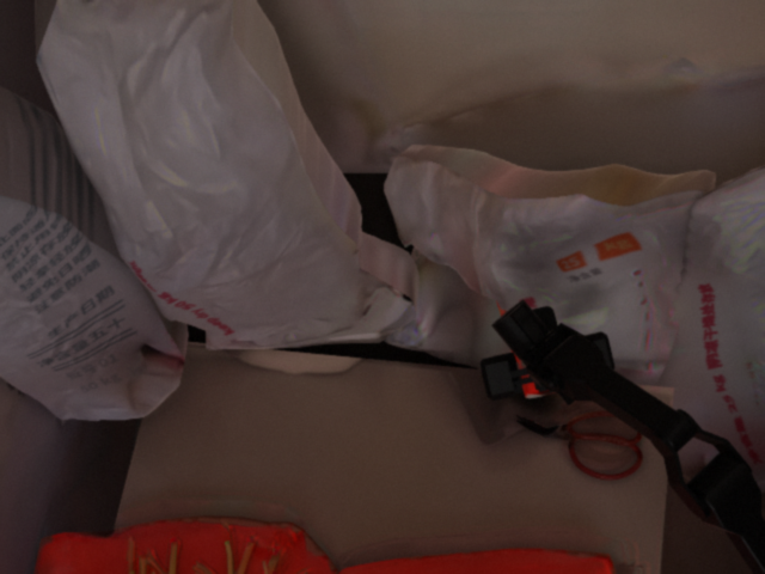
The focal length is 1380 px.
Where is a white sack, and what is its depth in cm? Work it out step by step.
Pixel: (144, 101)
Endpoints: (111, 229), (304, 113)
Size in the image = sqrt((304 - 111)^2 + (229 - 113)^2) = 225 px
Real size: about 30.1 cm
Depth = focal length * real size / size in the image = 1380 * 30.1 / 225 = 184.6 cm
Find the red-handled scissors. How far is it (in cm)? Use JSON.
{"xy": [558, 433], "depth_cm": 204.6}
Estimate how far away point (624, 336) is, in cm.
210.7
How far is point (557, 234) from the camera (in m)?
1.97
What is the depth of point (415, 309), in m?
2.14
